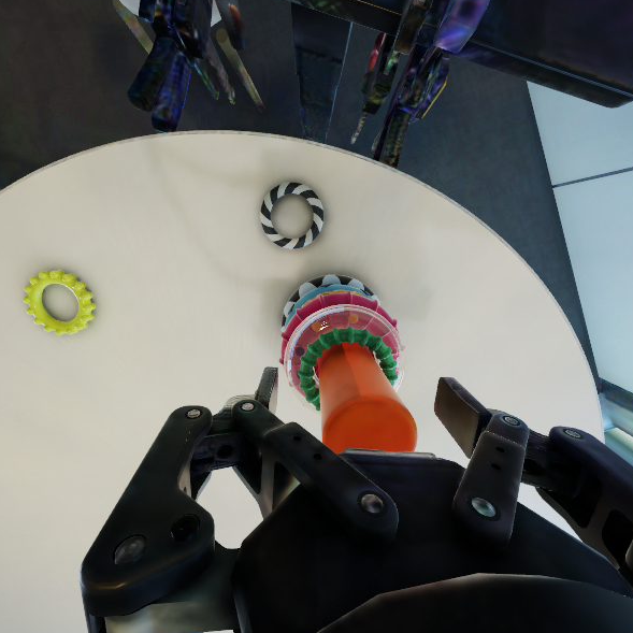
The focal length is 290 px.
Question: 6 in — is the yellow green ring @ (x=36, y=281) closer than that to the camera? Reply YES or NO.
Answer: NO.

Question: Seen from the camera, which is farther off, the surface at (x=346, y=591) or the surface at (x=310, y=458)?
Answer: The surface at (x=310, y=458).

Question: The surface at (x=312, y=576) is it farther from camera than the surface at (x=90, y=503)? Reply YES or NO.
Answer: NO.

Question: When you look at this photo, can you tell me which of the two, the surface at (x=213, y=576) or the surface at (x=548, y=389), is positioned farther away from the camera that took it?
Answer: The surface at (x=548, y=389).

